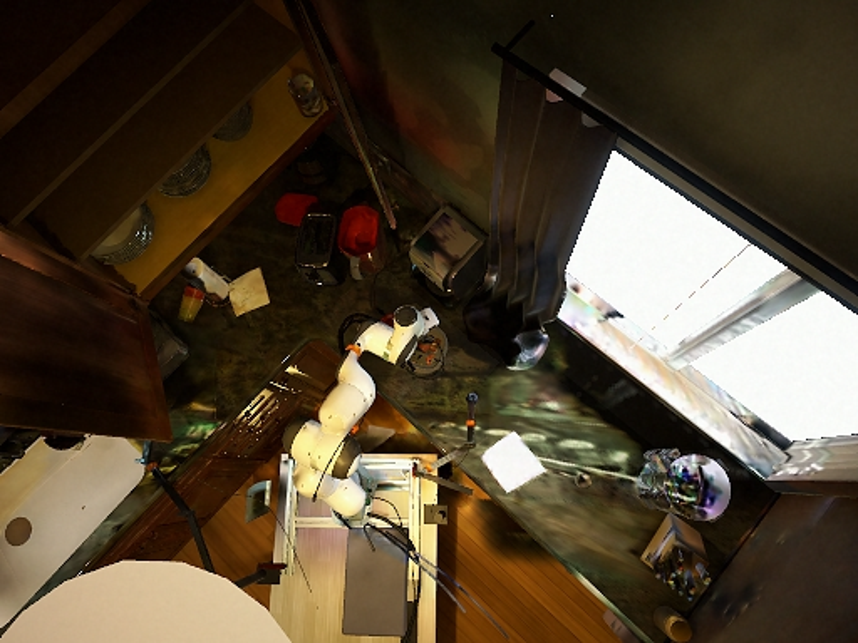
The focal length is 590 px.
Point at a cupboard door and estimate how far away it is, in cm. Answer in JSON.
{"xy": [310, 17], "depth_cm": 109.8}
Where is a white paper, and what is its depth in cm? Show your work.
Position in the image: (511, 459)
Endpoints: (497, 442), (526, 481)
Apparent size = √((526 − 497)² + (481 − 442)²) = 49 px
True size ≈ 16.6 cm
Depth = focal length × true size / apparent size = 590 × 16.6 / 49 = 199.9 cm
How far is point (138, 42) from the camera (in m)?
1.405
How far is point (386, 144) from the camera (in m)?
2.037
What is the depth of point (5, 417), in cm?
109.6
